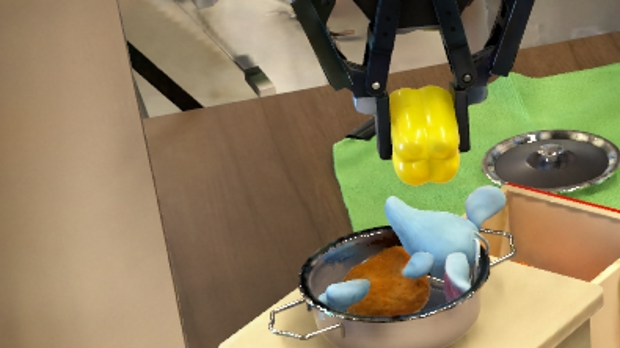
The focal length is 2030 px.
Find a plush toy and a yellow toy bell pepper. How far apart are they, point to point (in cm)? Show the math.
Plush toy: pixel (396, 281), depth ~ 103.6 cm
Yellow toy bell pepper: pixel (437, 157), depth ~ 113.3 cm
Difference in the image plane ~ 7.4 cm
Depth difference = 113.3 - 103.6 = 9.7 cm
Distance = sqrt(difference in the image plane**2 + depth difference**2) = sqrt(7.4**2 + 9.7**2) = 12.2 cm
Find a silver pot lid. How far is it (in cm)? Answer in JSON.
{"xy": [550, 165], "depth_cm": 141.5}
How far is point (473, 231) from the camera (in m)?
1.05
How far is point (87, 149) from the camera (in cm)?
125.1
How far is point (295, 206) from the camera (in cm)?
143.1
